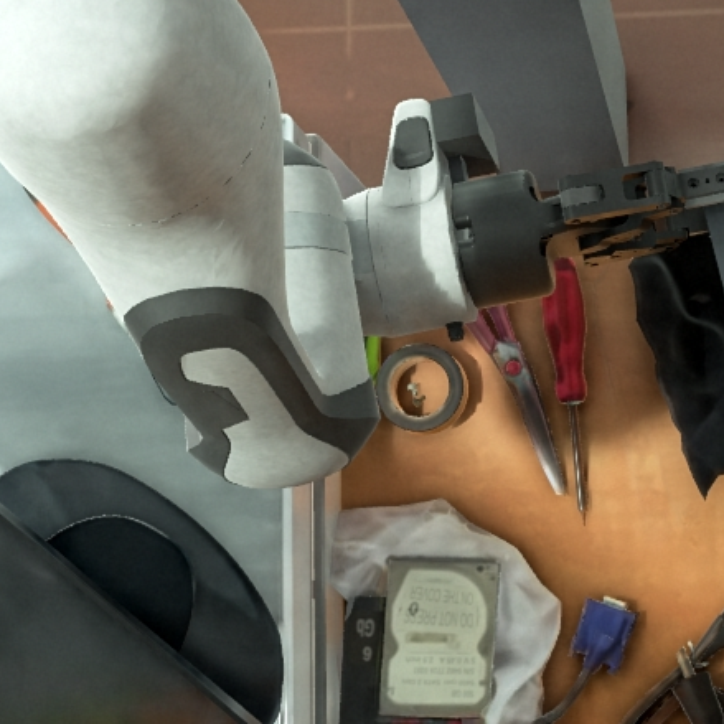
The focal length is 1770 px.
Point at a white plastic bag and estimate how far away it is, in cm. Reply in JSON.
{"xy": [368, 559], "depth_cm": 115.8}
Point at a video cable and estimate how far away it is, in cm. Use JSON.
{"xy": [591, 639], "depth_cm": 114.7}
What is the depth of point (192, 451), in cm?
90.5
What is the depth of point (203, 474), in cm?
110.3
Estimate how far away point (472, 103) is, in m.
1.009
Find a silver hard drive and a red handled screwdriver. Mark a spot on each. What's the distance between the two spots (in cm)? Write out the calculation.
Silver hard drive: at (444, 639), depth ≈ 113.9 cm
Red handled screwdriver: at (561, 343), depth ≈ 118.3 cm
Gap across the image ≈ 20.0 cm
Depth gap = 118.3 − 113.9 = 4.4 cm
Distance = √(gap across the image² + depth gap²) = √(20.0² + 4.4²) = 20.5 cm
